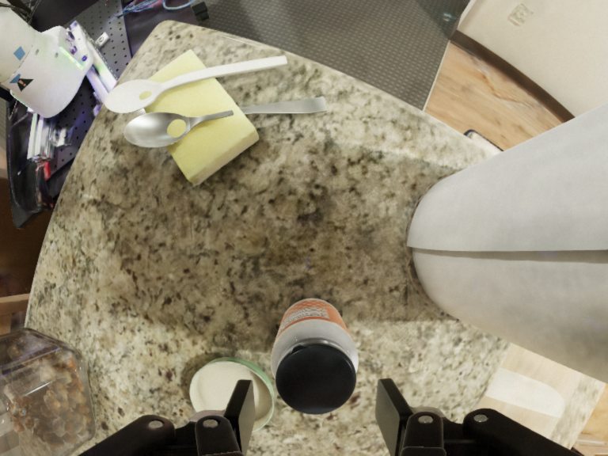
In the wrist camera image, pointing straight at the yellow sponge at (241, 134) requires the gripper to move up.
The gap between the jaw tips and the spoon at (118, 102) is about 10.9 inches.
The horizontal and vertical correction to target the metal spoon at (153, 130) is 5.2 inches left and 6.6 inches up.
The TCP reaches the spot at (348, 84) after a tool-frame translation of 1.4 inches right, 8.6 inches up and 4.3 inches forward.
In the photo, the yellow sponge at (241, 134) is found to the left of the gripper.
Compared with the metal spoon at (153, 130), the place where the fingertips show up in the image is lower.
